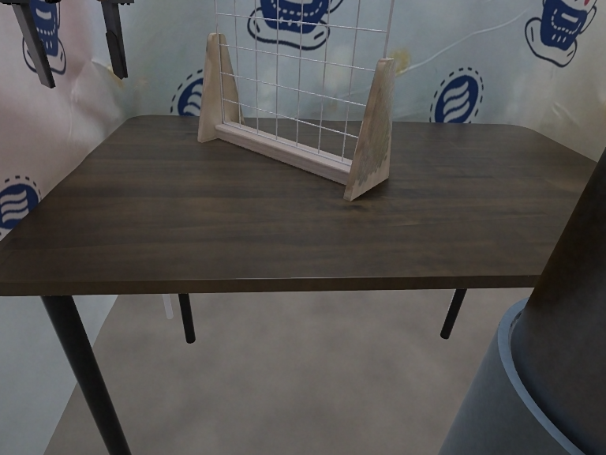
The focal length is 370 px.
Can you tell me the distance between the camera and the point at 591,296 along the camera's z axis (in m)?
0.190

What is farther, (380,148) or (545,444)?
(380,148)

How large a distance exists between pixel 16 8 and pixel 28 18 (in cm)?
1.5

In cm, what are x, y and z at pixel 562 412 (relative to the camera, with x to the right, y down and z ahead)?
(14.9, 10.6, 21.2)

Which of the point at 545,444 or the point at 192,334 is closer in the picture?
the point at 545,444

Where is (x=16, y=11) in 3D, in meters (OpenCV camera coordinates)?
(-0.303, -0.228, 0.391)

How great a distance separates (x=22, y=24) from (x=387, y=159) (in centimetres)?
50.2

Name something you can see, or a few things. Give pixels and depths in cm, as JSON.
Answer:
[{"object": "white wire grid panel", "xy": [342, 27], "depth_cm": 52.6}, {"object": "light wooden stand", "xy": [366, 177], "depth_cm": 57.8}]

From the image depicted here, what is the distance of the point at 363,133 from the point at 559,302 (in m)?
0.370

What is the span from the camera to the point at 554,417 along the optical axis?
0.712 feet

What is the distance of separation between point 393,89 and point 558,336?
42.1 centimetres

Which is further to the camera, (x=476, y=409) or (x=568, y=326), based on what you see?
(x=476, y=409)

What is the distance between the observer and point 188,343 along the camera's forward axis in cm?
123.5

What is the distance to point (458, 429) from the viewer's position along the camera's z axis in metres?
0.316

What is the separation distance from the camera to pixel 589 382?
0.637 ft

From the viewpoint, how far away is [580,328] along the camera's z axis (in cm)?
19.7

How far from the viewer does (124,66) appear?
0.483m

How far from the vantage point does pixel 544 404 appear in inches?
8.76
